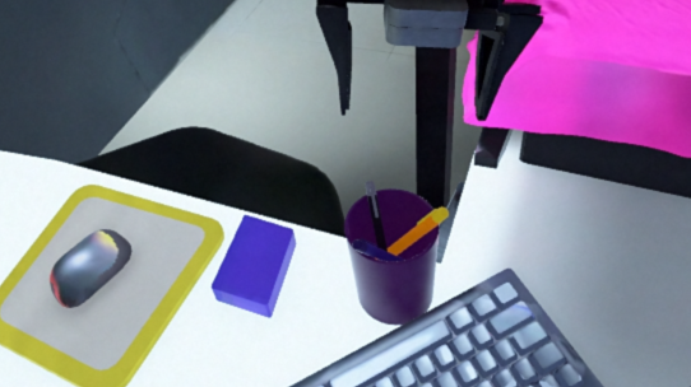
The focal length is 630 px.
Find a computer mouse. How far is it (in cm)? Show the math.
Location: (83, 270)
Endpoints: (72, 248), (104, 284)
Size in the image = sqrt((104 - 72)^2 + (284 - 248)^2) = 48 px
Actual size ≈ 5.1 cm
Distance from the camera = focal length * actual size / size in the image = 630 * 5.1 / 48 = 66.9 cm
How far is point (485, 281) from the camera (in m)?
0.59
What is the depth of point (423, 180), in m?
1.23
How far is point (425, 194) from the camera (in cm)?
125.9
